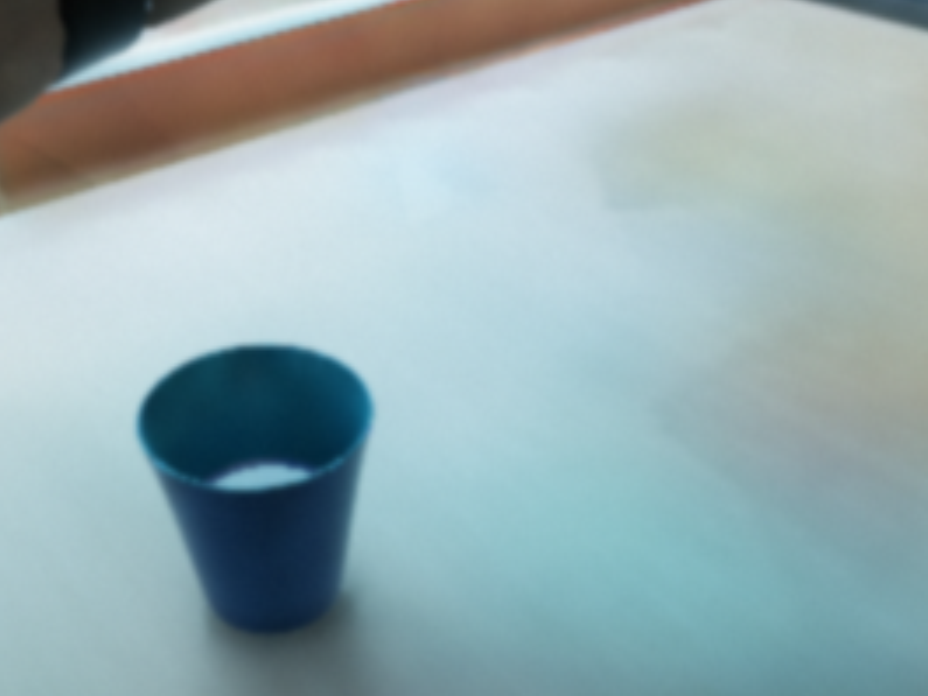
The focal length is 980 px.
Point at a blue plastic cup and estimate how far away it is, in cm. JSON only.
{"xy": [285, 522], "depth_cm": 30.4}
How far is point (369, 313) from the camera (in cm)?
51.1
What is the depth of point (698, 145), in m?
0.66
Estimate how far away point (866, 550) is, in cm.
37.3
